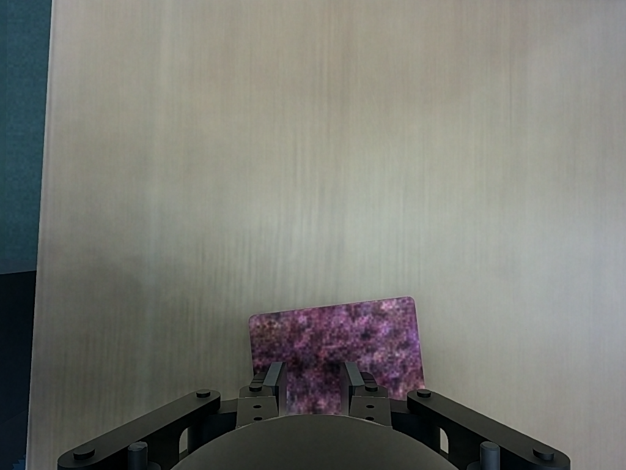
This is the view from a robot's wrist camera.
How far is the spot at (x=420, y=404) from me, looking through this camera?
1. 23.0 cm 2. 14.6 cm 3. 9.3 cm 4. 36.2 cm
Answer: 2
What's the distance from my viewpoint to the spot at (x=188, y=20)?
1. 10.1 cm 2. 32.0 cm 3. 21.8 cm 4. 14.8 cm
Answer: 3
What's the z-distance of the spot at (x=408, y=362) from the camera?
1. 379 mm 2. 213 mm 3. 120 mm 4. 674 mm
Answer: 2
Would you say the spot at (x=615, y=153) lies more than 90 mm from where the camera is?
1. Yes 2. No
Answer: 1
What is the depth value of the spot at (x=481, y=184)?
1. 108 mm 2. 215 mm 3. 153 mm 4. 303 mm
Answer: 2
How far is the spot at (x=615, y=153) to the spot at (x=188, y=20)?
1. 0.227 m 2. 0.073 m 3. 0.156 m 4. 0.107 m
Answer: 1
